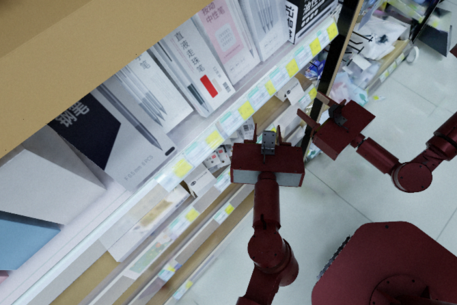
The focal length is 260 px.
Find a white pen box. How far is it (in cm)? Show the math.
Pixel: (190, 73)
Edge pixels: (176, 84), (213, 55)
Size in the image = sqrt((213 - 176)^2 + (84 - 55)^2) = 47 px
Physical size: about 7.5 cm
Distance from the camera = focal length * physical size / size in the image = 260 * 7.5 / 47 = 41.5 cm
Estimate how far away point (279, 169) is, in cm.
49.1
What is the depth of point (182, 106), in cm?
43.2
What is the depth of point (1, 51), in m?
0.186
